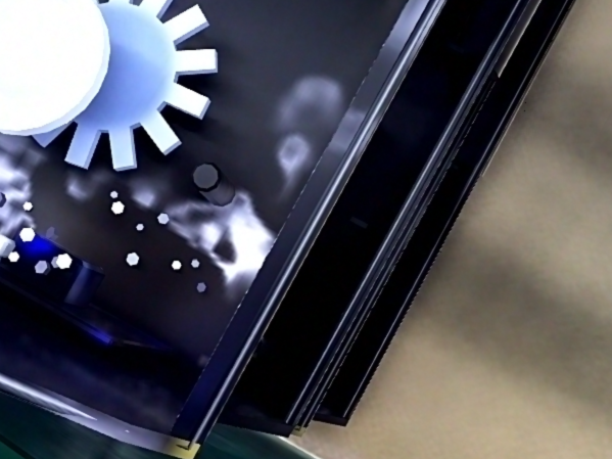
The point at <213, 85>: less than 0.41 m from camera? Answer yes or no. yes
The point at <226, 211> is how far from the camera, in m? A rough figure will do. about 0.22 m
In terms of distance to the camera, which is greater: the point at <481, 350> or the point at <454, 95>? the point at <481, 350>
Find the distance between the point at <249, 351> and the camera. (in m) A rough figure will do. about 0.15 m
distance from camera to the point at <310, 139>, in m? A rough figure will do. about 0.22 m
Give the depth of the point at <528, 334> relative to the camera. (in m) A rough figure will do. about 0.38 m
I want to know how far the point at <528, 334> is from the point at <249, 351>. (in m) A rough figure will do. about 0.25 m
